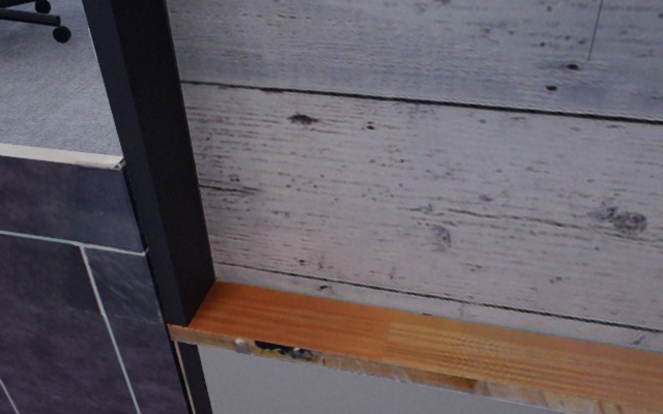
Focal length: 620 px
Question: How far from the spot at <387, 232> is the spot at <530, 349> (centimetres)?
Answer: about 9.0 centimetres

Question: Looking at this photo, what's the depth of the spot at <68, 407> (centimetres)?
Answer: about 39.5 centimetres

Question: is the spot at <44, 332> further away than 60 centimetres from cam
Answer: no

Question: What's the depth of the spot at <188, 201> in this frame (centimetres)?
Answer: about 30.2 centimetres

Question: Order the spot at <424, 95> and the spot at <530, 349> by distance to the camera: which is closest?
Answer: the spot at <424, 95>

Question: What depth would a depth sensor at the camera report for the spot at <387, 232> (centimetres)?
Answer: about 29.7 centimetres

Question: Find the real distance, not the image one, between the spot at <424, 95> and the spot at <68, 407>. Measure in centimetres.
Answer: about 30.3 centimetres

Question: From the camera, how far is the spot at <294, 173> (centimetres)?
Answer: about 29.1 centimetres

